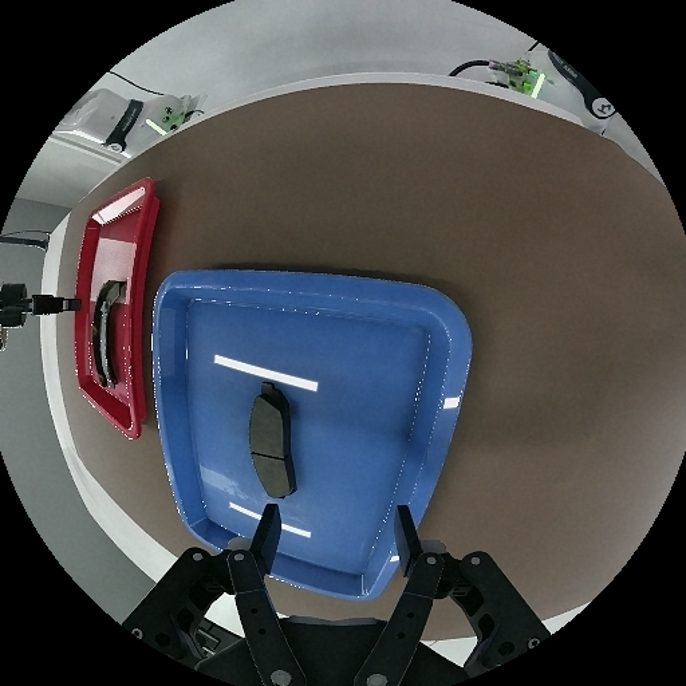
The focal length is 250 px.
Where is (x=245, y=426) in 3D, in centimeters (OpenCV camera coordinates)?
(-8.8, 7.6, 20.5)

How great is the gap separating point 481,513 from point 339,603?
0.268 m

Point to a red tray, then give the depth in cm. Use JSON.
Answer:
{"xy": [114, 224], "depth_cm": 24.2}

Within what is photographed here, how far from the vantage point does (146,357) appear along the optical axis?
23.8 centimetres

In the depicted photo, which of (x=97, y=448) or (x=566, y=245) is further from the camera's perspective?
(x=97, y=448)

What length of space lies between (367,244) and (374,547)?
0.279 metres

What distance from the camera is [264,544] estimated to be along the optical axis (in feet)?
0.269

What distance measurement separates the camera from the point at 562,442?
14.0 cm

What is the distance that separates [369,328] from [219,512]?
290mm

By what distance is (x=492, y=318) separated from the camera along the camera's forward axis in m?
0.155

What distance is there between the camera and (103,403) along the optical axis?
24.8 centimetres

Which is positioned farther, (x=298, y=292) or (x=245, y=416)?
(x=245, y=416)

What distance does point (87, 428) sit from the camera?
0.342 metres

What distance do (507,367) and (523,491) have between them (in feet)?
0.401

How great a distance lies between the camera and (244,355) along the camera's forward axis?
197 millimetres

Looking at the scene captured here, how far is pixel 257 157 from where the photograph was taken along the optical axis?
182 mm

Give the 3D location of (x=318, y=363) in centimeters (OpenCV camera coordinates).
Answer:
(-1.8, 1.5, 18.3)

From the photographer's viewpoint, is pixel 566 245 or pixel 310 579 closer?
pixel 566 245
